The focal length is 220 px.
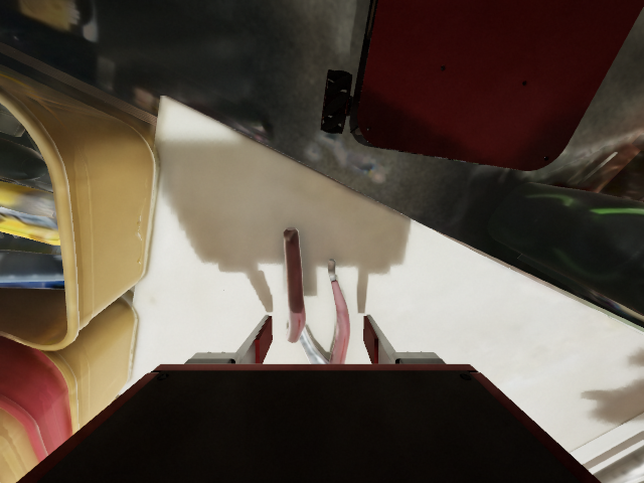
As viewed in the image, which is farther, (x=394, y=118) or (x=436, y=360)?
(x=394, y=118)

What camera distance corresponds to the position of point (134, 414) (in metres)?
0.082

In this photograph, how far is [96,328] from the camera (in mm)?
186

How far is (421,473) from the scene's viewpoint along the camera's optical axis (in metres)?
0.062

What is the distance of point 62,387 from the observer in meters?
0.162

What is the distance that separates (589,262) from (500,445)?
880mm

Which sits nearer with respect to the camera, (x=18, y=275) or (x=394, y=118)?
(x=18, y=275)

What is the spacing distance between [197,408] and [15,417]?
153 mm

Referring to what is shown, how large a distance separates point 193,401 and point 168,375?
26 millimetres

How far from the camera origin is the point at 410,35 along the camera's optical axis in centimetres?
47.5

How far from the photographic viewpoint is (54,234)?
136 millimetres

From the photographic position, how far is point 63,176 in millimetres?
101

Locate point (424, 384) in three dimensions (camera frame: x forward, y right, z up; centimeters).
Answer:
(9.7, 4.5, -6.3)

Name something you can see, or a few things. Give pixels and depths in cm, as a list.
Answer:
- red handled pliers (290, 238): 17.0 cm
- tan tub (112, 175): 12.8 cm

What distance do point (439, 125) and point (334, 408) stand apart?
0.642 meters

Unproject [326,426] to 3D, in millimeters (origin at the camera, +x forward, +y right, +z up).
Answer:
(77, 2, -64)

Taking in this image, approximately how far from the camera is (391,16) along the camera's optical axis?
463 mm

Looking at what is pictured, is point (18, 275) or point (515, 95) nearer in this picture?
point (18, 275)
